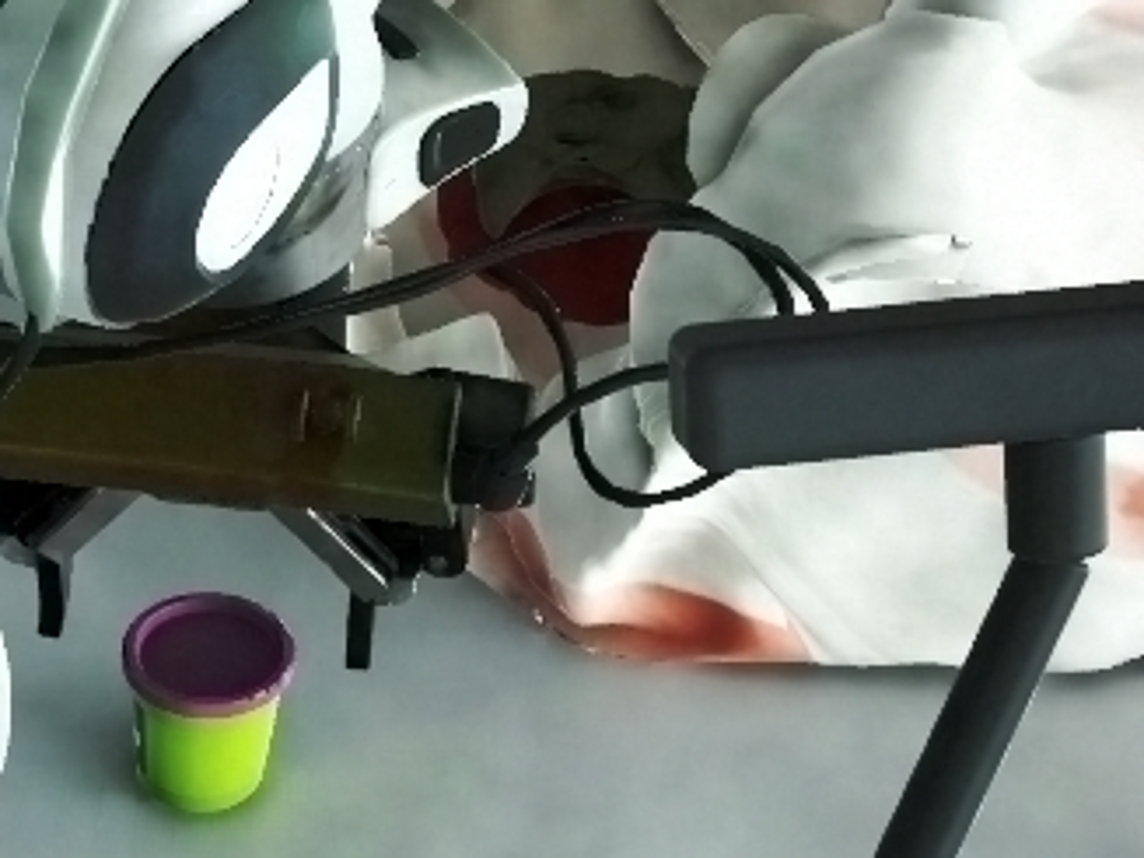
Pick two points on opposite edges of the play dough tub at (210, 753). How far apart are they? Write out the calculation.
Real size ≈ 3.8 cm
Edge pixels: (137, 750), (265, 756)
Size in pixels = √((265 − 137)² + (756 − 750)²) = 128 px
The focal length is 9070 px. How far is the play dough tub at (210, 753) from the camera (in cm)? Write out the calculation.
Depth = focal length × real size / size in pixels = 9070 × 3.8 / 128 = 269.3 cm
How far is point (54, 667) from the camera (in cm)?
274.9
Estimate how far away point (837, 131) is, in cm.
262.3
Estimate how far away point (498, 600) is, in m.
2.769
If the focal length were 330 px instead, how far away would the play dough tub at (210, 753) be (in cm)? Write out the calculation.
Depth = focal length × real size / size in pixels = 330 × 3.8 / 128 = 9.8 cm
